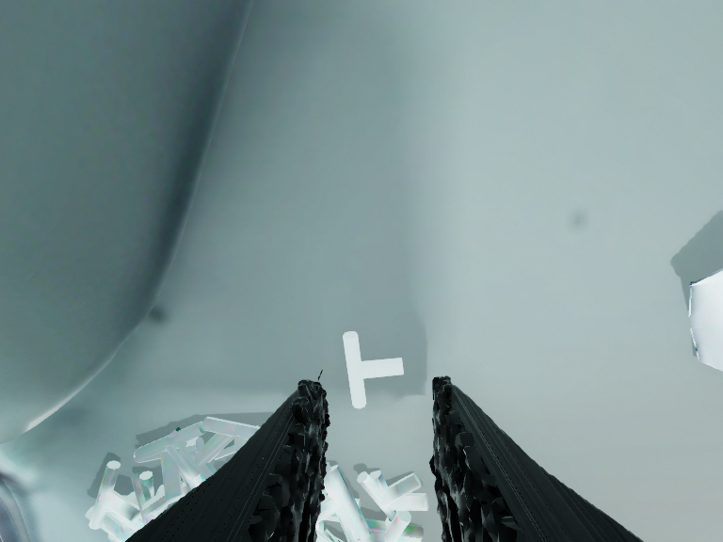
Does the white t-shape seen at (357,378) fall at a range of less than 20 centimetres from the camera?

Yep.

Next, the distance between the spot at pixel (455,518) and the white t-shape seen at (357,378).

Roughly 3.5 centimetres.

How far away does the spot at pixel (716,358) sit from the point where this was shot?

Roughly 10.0 centimetres.

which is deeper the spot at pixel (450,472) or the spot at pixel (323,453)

The spot at pixel (323,453).

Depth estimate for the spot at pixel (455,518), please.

Roughly 7.7 centimetres.

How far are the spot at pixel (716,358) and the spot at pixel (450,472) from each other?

Roughly 6.7 centimetres.

